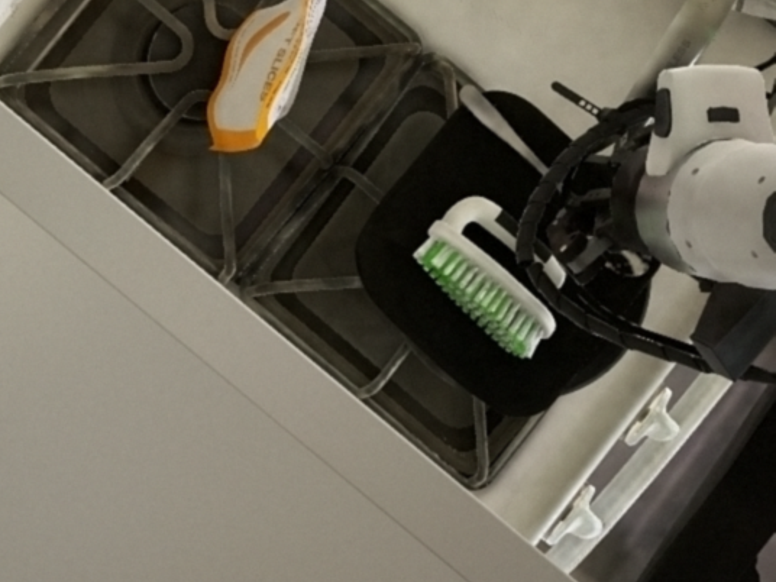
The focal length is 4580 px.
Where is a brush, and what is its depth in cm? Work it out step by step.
Pixel: (468, 268)
Edge pixels: (441, 218), (554, 331)
Span in pixels = √((554 - 441)² + (331 - 218)²) = 160 px
Actual span ≈ 10.4 cm
Distance from the camera = focal length × actual span / span in pixels = 4580 × 10.4 / 160 = 297.7 cm
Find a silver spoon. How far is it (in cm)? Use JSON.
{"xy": [503, 129], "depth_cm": 301.2}
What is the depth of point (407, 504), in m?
2.482
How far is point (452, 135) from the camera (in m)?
3.014
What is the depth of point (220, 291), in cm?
247.1
